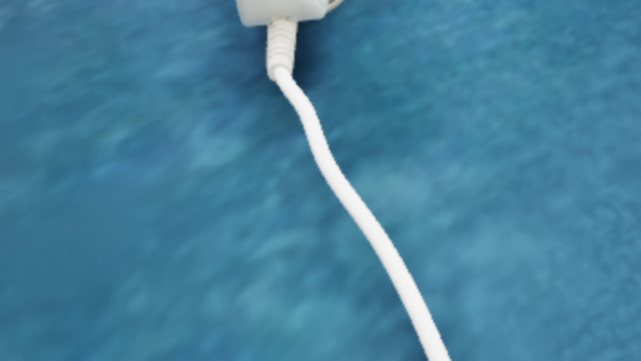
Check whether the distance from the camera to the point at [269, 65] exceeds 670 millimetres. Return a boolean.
false
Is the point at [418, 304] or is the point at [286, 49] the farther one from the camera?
the point at [286, 49]
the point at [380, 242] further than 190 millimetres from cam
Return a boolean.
true
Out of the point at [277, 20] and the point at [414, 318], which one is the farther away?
the point at [277, 20]
